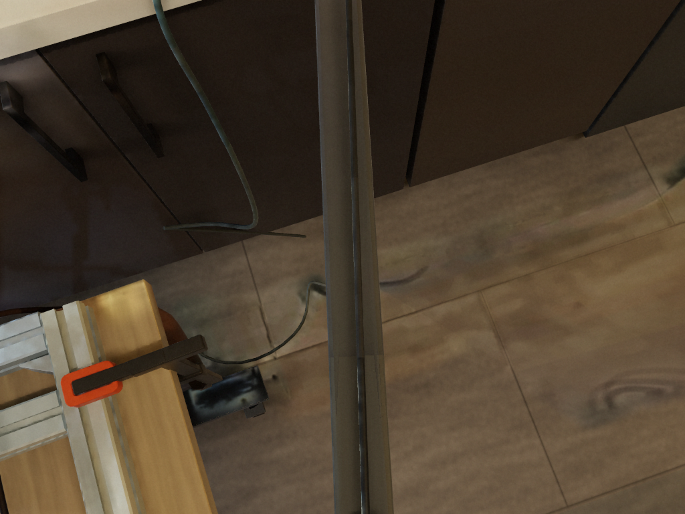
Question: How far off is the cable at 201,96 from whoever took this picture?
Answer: 2.3 ft

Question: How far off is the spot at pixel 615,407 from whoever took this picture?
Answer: 4.3 ft

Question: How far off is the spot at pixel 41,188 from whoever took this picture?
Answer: 2.9 ft

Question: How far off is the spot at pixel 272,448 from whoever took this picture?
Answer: 4.3 ft

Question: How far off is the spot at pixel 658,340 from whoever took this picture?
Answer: 4.4 ft

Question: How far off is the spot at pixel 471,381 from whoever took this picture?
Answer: 4.3 ft

